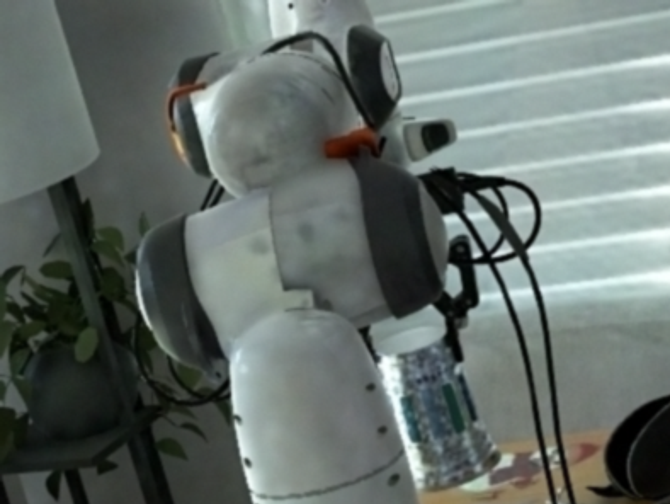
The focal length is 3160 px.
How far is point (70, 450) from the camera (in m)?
4.466
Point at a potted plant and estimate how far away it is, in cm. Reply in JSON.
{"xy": [87, 395], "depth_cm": 446.5}
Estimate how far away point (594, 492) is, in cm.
290.5
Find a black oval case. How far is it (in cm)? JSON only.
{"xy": [640, 467], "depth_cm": 281.2}
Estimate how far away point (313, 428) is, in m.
2.090
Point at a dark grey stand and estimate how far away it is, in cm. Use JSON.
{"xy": [136, 431], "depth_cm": 450.2}
